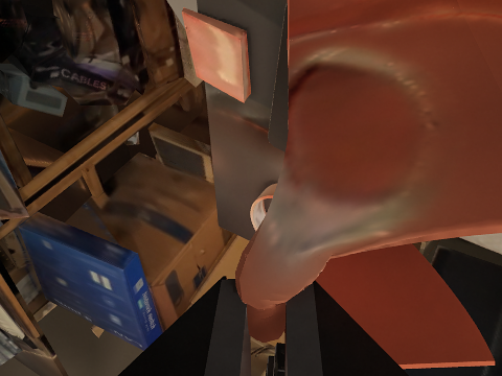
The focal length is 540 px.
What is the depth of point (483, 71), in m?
0.16
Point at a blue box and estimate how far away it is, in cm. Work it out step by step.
Location: (83, 290)
Endpoints: (23, 239), (155, 310)
Size in pixels = sqrt((155 - 23)^2 + (310 - 239)^2) = 150 px
Actual size: about 39.8 cm
Depth = focal length * actual size / size in pixels = 540 * 39.8 / 150 = 143.3 cm
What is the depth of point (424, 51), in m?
0.17
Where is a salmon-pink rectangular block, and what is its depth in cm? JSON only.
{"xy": [207, 38], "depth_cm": 47.7}
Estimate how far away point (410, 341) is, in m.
0.16
